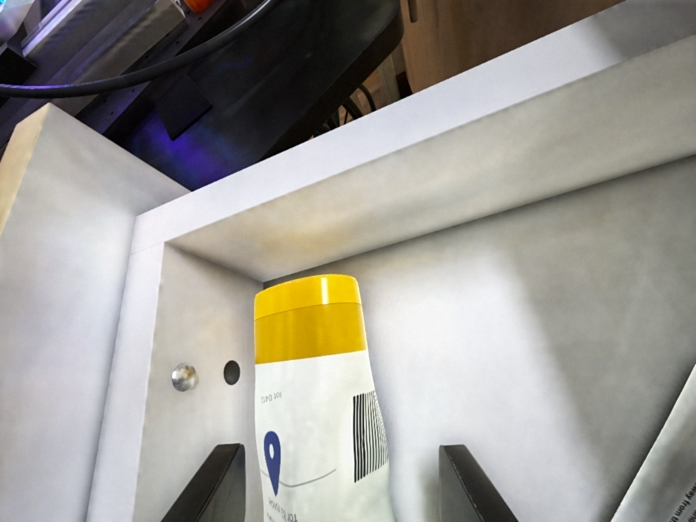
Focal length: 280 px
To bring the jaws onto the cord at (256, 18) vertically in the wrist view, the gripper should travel nineteen centimetres up.
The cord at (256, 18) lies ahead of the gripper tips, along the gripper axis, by eight centimetres.
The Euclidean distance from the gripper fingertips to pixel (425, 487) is four centimetres.
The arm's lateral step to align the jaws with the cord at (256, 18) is five centimetres left.
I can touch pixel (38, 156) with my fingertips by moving nine centimetres left, nine centimetres up and one centimetre forward.
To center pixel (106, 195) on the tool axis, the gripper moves eight centimetres left and eight centimetres up.
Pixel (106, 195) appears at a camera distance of ten centimetres.
